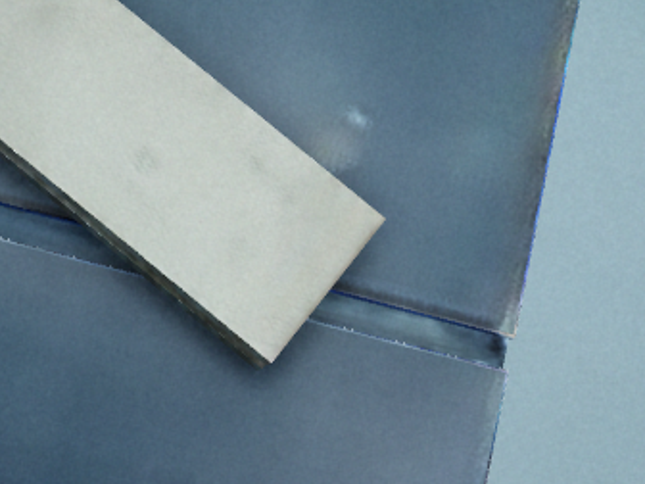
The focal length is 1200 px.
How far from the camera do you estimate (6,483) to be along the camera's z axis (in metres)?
0.402

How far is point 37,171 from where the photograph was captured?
0.391 m

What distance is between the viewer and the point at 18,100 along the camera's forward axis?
0.389 metres

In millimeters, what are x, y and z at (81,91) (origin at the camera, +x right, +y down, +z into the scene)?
(-80, -50, 392)

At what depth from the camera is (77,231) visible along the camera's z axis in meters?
0.423

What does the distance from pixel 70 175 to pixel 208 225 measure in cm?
4.8

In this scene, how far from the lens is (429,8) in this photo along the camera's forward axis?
0.450 meters

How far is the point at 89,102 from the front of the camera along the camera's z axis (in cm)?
39.2

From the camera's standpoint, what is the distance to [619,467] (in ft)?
4.069

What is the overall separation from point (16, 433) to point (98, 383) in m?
0.032

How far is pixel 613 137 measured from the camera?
1295 mm

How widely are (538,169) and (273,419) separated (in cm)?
13.4

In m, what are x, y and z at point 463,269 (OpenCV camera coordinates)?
(0.051, 0.010, 0.436)
